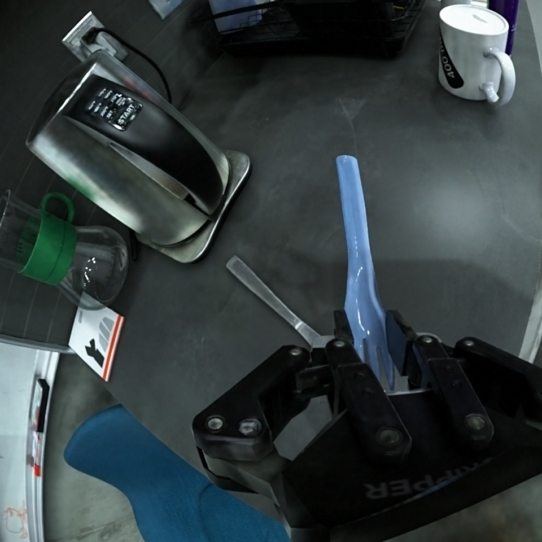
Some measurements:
[INFO] the white mug seen at column 459, row 66 offset above or below gripper aim (wrist camera): 23.7 cm up
[INFO] jaw alignment to the silver electric kettle seen at column 96, row 149: 21.5 cm to the left, 12.3 cm up
[INFO] in-hand camera vertical offset from the gripper's centerline to the glass coffee carafe: 1.7 cm up
[INFO] gripper approach offset of the silver knife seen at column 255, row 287: 14.9 cm
[INFO] the white mug seen at column 459, row 66 L-R distance from jaws: 15.0 cm to the right
[INFO] the white mug seen at column 459, row 66 depth along approach from the gripper tips: 17.1 cm
